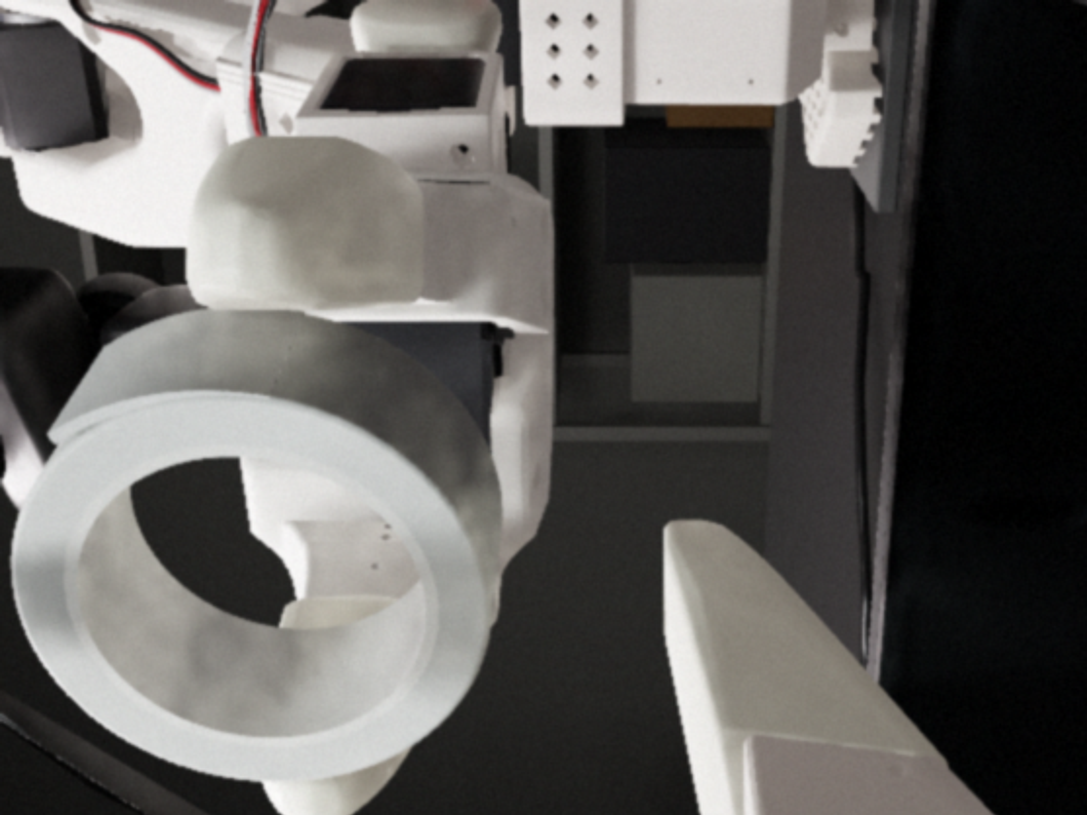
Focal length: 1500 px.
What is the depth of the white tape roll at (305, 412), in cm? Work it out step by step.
Actual size ≈ 4.5 cm
Opposite edges: (41, 470), (491, 620)
Apparent size = √((491 − 41)² + (620 − 470)²) = 474 px
Depth = focal length × actual size / apparent size = 1500 × 4.5 / 474 = 14.2 cm
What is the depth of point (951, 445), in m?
0.21
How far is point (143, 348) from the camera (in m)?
0.15
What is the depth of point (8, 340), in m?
0.24
